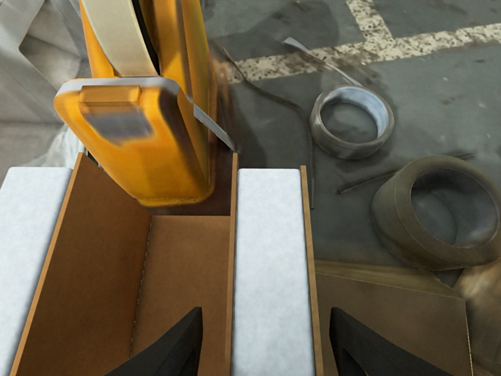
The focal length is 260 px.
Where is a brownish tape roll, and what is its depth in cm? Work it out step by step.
Location: (413, 249)
Edges: (436, 155), (436, 270)
Size in the image = 270 - 155 = 115 px
Real size ≈ 10.6 cm
Depth = focal length * real size / size in the image = 260 * 10.6 / 115 = 24.0 cm
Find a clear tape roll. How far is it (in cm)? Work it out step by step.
Location: (366, 97)
Edges: (312, 109), (390, 135)
Size in the image = sqrt((390 - 312)^2 + (135 - 109)^2) = 82 px
Real size ≈ 8.9 cm
Depth = focal length * real size / size in the image = 260 * 8.9 / 82 = 28.2 cm
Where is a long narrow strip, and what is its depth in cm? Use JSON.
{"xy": [313, 200], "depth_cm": 27.3}
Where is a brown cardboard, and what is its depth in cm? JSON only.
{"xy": [311, 268], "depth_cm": 9.4}
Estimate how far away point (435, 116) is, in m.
0.32
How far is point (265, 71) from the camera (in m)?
0.35
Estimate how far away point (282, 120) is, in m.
0.32
